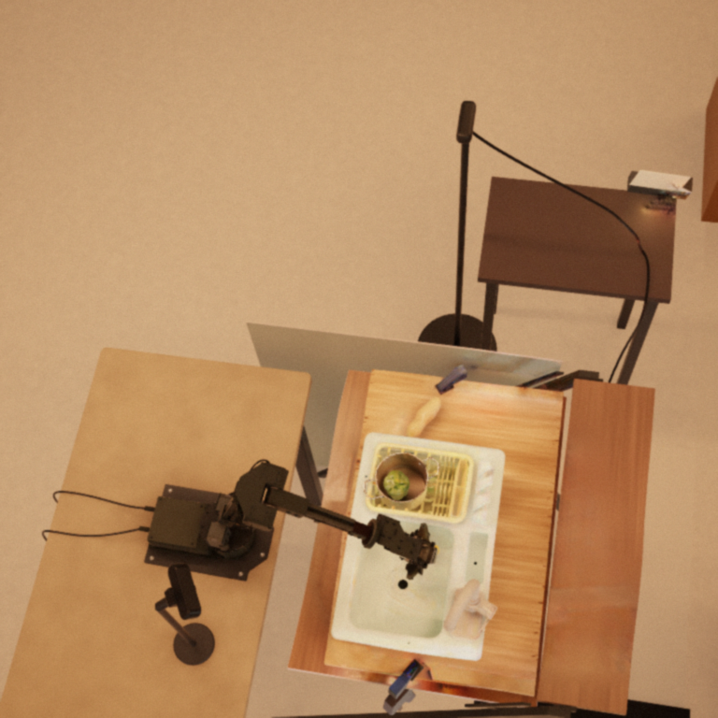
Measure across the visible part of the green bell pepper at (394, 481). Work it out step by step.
Actual span ≈ 5.3 cm
Edges: (387, 474), (406, 494)
Apparent span = sqrt((406 - 387)^2 + (494 - 474)^2) = 28 px
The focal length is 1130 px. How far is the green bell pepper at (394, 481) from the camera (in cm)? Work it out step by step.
Distance = focal length * actual span / apparent span = 1130 * 5.3 / 28 = 213.9 cm
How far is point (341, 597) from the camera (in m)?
1.990
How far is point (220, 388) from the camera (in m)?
2.292
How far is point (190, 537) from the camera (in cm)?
210.8
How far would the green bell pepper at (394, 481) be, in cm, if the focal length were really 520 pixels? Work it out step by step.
Distance = focal length * actual span / apparent span = 520 * 5.3 / 28 = 98.4 cm
